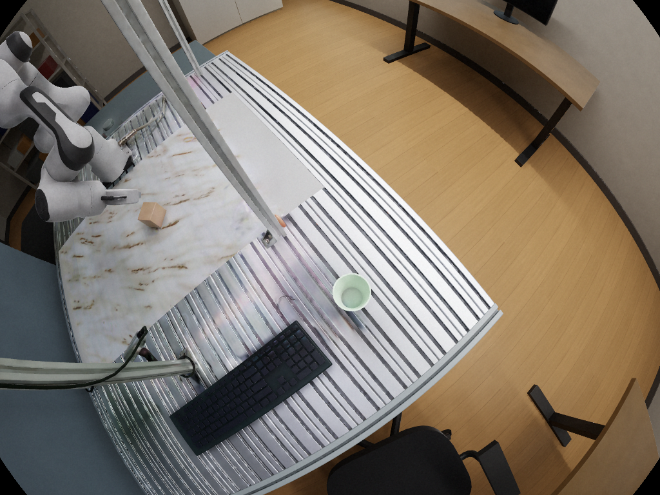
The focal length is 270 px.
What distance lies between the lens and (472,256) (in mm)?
1372

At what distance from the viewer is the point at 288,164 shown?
2.462ft

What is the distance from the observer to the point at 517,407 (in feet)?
3.521

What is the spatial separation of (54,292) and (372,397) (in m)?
1.262

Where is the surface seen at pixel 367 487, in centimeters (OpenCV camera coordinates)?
(12.8, 82.9, 66.5)

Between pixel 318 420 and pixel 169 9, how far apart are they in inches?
56.84

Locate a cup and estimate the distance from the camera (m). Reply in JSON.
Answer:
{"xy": [350, 285], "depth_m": 0.611}

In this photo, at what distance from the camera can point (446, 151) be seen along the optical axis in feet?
5.250

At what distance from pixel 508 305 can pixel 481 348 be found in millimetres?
293

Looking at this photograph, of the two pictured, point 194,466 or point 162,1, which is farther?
point 162,1

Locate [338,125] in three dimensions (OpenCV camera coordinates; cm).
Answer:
(6.0, -83.9, 172.4)

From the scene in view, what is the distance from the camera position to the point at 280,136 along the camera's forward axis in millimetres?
789

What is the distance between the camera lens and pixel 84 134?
0.361 meters

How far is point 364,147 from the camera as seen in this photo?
1646 mm

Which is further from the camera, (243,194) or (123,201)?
(123,201)

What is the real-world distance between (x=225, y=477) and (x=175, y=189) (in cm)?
86.9

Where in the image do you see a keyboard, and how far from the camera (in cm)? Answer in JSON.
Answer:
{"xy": [224, 397], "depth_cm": 54.4}

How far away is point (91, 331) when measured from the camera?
0.633 metres

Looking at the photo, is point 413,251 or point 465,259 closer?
point 413,251
